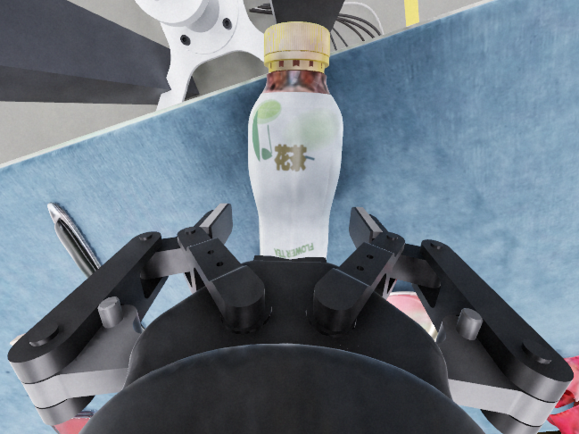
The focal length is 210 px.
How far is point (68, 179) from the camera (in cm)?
19.2
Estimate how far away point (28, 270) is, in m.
0.233
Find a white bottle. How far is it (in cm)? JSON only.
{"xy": [299, 139], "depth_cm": 11.1}
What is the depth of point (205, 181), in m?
0.189
